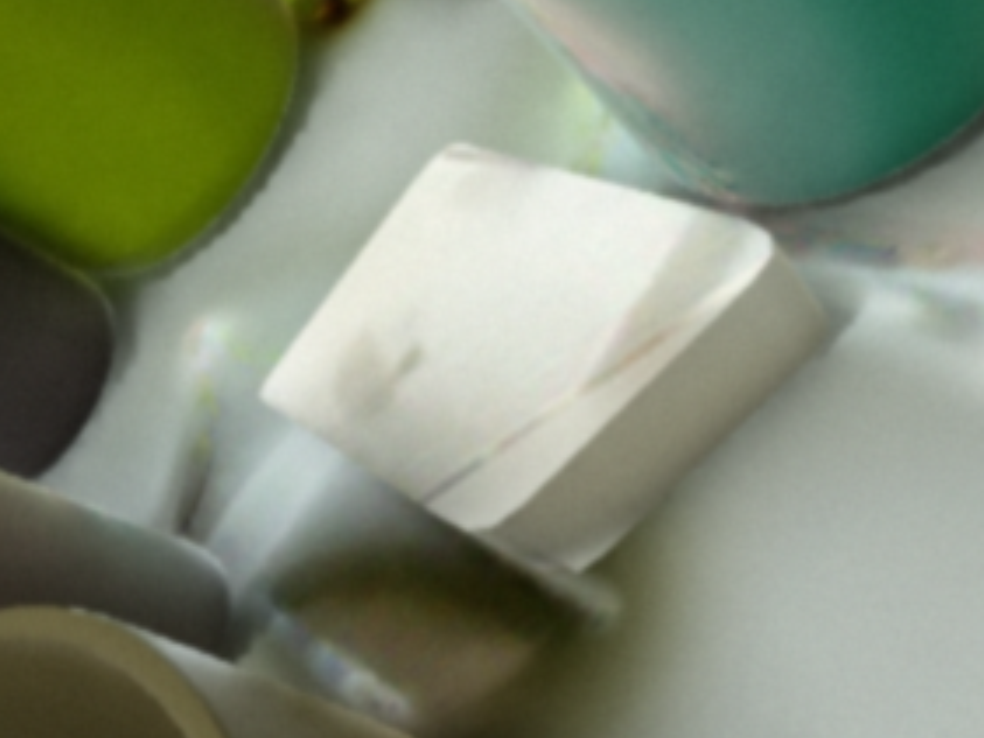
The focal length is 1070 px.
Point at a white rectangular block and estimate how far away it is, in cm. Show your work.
Location: (569, 334)
Edges: (434, 510), (664, 199)
Size in pixels = √((664 - 434)² + (510 - 199)²) = 387 px
Physical size ≈ 5.2 cm
Distance from the camera = focal length × physical size / size in pixels = 1070 × 5.2 / 387 = 14.4 cm
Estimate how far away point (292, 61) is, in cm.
23.9
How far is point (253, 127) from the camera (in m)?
0.230
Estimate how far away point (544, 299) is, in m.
0.149
